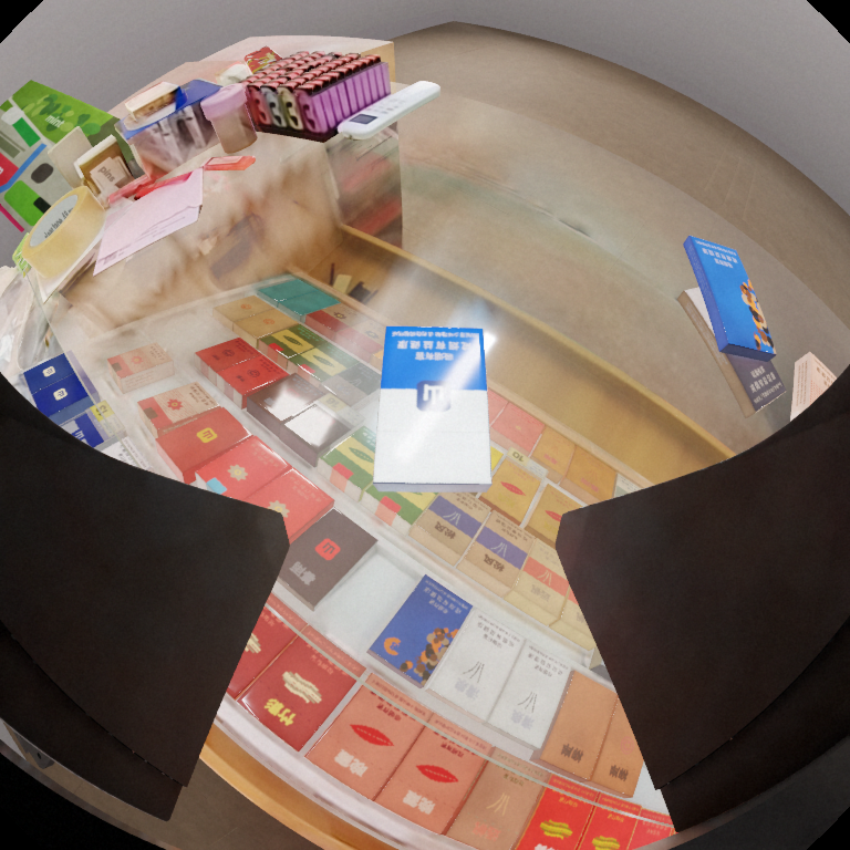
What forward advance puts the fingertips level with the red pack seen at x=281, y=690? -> 4.2 centimetres
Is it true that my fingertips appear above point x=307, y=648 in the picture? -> yep
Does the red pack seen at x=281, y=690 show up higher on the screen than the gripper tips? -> nope
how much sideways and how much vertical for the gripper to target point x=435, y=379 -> right: 0.6 centimetres, up: 0.7 centimetres
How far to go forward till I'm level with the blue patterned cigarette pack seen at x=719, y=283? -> 15.8 centimetres
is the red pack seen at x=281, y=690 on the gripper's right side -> nope
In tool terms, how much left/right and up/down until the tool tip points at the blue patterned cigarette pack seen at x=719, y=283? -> right: 21.2 centimetres, up: 7.0 centimetres
